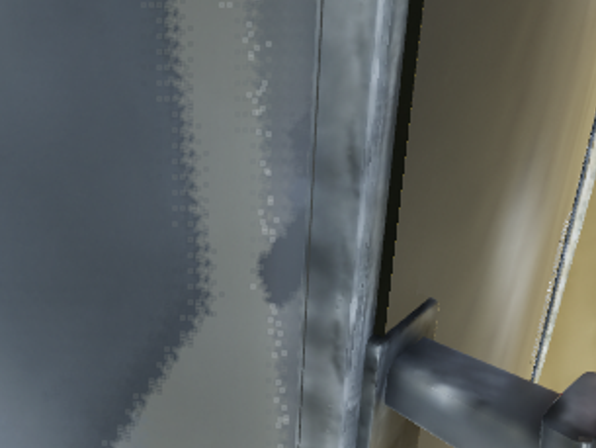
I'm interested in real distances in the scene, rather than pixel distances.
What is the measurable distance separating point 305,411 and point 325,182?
0.187 feet

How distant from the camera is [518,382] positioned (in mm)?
185

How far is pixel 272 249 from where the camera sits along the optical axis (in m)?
0.178

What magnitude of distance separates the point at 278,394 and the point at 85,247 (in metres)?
0.054

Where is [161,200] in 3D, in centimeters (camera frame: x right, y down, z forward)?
(-2.8, -0.5, 18.1)

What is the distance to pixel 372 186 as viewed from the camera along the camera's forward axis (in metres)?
0.164

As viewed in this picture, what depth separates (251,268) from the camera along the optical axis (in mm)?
182

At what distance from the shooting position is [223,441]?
0.688ft

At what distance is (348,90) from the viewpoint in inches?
6.11

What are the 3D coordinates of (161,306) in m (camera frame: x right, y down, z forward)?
(-0.031, 0.018, 0.196)

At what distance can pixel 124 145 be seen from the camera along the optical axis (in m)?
0.178

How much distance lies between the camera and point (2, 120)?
186 millimetres

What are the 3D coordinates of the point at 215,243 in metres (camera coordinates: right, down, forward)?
(-0.017, 0.004, 0.182)

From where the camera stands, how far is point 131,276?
194 millimetres

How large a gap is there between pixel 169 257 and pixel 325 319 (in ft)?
0.118
